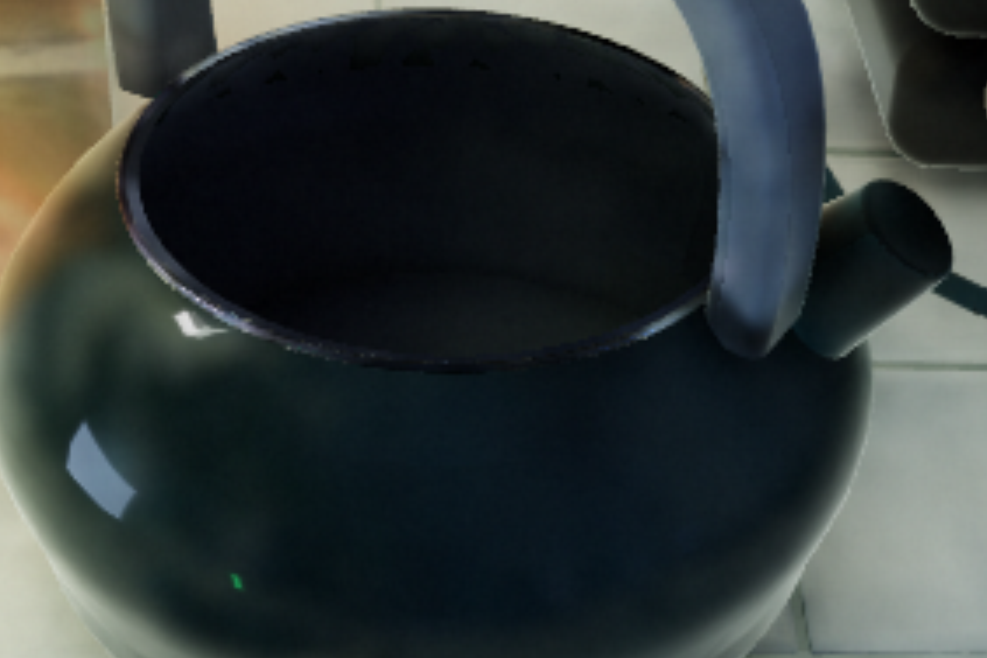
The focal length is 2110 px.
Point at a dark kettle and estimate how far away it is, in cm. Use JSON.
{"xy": [264, 327], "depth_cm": 42.0}
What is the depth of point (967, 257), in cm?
64.3
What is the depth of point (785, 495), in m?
0.451
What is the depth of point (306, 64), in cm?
54.3
